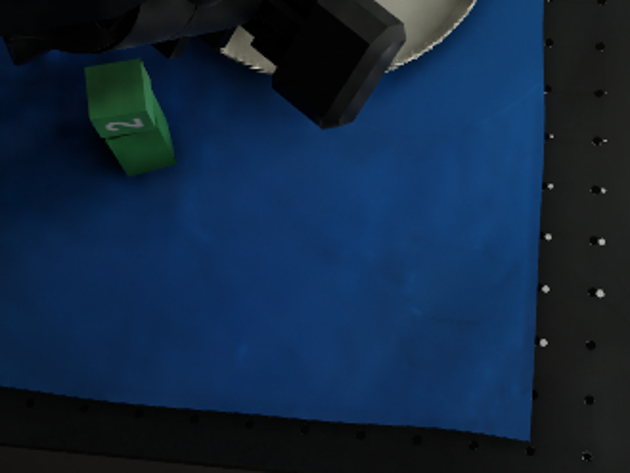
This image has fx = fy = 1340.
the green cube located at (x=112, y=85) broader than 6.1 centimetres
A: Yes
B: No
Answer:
B
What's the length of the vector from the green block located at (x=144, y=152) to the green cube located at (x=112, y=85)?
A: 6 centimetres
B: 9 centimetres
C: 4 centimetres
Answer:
A
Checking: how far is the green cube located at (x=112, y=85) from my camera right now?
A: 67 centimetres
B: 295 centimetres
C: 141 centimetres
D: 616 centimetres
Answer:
A
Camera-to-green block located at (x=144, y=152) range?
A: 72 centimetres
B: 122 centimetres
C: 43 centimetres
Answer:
A
